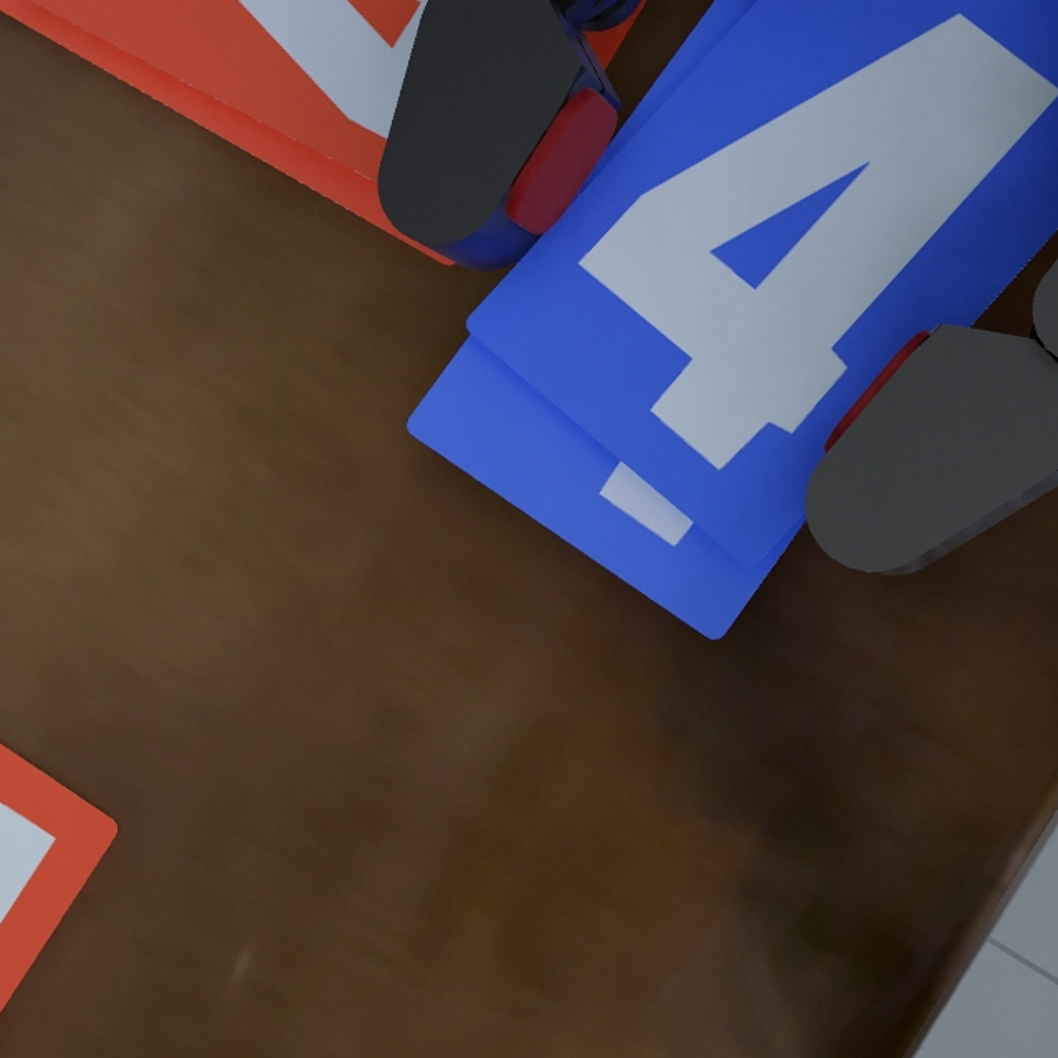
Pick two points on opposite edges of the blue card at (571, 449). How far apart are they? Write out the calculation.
Actual span ~ 7.8 cm
Endpoints: (448, 364), (762, 580)
Span in pixels = sqrt((762 - 448)**2 + (580 - 364)**2) = 381 px
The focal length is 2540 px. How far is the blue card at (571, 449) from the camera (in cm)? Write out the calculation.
Depth = focal length * actual span / span in pixels = 2540 * 7.8 / 381 = 52.0 cm
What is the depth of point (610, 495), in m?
0.51
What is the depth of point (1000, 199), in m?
0.51
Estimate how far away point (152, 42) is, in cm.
57.5
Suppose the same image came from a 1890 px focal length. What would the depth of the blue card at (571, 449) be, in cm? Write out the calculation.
Depth = focal length * actual span / span in pixels = 1890 * 7.8 / 381 = 38.7 cm
